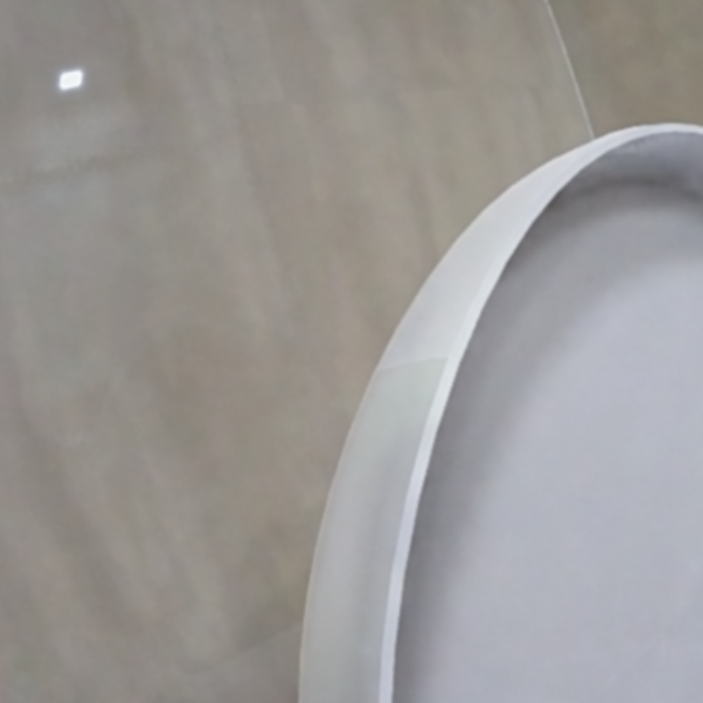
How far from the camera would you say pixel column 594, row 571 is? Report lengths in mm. It's roughly 227 mm from the lens.
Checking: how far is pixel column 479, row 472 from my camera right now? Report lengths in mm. About 196 mm.
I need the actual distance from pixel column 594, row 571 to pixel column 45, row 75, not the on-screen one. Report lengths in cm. Straight line: 54.0 cm.
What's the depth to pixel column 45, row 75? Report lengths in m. About 0.464 m.
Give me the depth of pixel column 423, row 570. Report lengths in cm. It's roughly 18.5 cm from the lens.
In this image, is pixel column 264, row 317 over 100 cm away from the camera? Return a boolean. false
